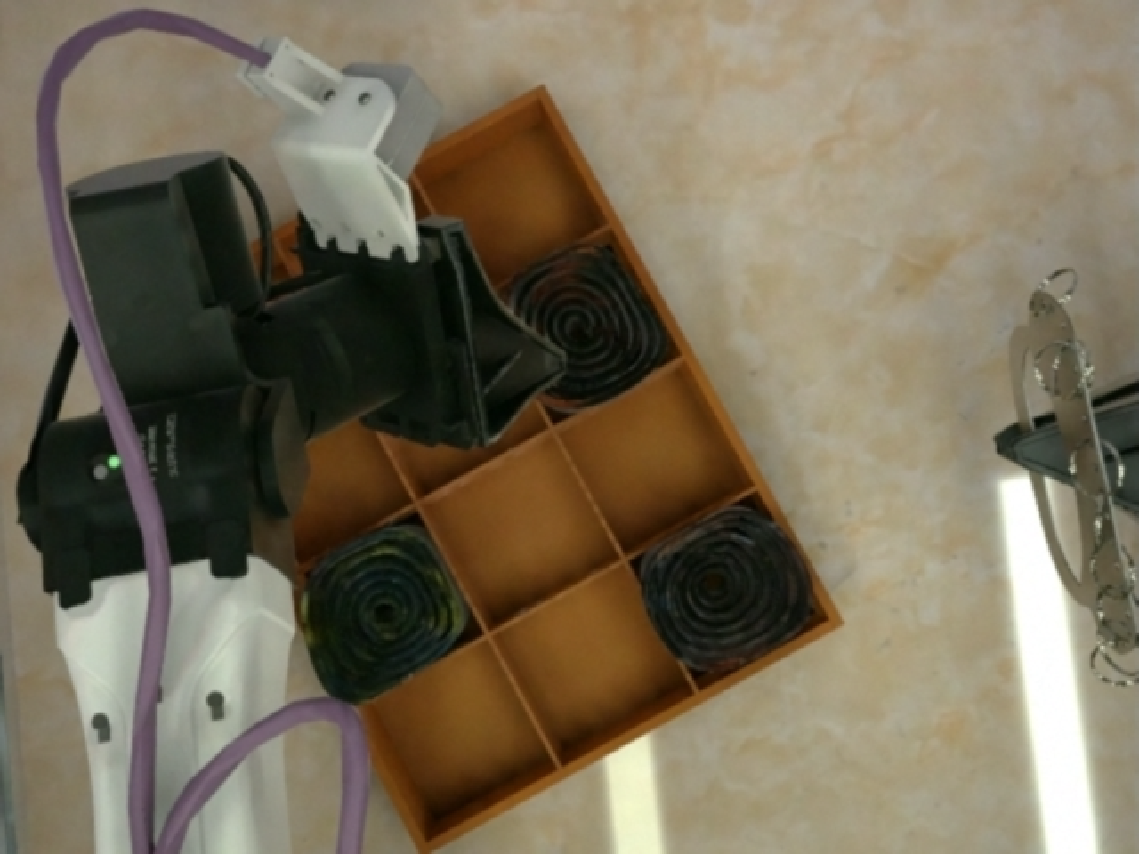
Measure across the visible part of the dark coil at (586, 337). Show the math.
Physical span ≈ 8.7 cm
Edges: (546, 256), (617, 398)
Apparent span = √((617 - 546)² + (398 - 256)²) = 159 px
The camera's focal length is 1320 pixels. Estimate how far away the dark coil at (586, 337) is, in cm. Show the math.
Depth = focal length · physical span / apparent span = 1320 · 8.7 / 159 = 72.2 cm
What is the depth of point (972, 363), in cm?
78.4
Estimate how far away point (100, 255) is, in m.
0.45
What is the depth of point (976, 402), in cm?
78.3
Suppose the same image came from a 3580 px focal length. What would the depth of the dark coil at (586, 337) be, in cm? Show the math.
Depth = focal length · physical span / apparent span = 3580 · 8.7 / 159 = 195.9 cm
